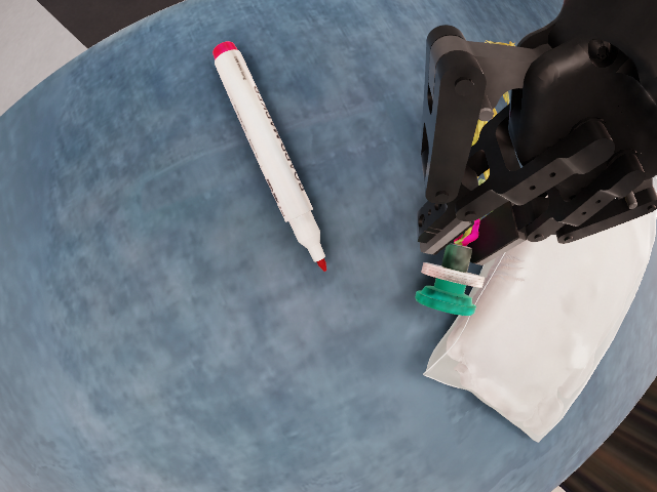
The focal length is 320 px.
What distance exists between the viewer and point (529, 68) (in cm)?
6.2

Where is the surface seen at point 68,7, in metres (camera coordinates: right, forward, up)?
(-0.247, 0.162, 0.226)

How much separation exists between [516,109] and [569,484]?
66.3 cm

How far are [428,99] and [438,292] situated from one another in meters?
0.102

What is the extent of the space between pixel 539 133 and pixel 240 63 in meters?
0.142

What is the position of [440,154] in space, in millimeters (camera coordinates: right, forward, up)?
(34, 89, 28)

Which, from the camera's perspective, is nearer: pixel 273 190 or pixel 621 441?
pixel 273 190

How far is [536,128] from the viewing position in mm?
74

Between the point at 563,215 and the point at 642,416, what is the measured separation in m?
0.671

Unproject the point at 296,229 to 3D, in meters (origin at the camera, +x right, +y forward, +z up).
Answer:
(-0.016, 0.157, 0.008)

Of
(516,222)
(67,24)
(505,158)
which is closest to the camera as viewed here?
(505,158)

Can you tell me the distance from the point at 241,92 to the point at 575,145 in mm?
145

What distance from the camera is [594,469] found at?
1.056 ft

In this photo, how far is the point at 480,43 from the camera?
6.7 cm

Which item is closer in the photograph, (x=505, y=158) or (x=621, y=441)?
(x=505, y=158)

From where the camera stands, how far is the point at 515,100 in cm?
8.3

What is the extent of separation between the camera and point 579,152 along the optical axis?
0.221ft

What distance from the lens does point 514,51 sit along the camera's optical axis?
0.064 m

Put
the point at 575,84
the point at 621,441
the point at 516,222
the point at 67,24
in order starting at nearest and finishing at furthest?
the point at 575,84, the point at 516,222, the point at 67,24, the point at 621,441

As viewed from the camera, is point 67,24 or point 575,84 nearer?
point 575,84

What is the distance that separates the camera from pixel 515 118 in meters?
0.085

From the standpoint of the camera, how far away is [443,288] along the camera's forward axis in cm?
16.1
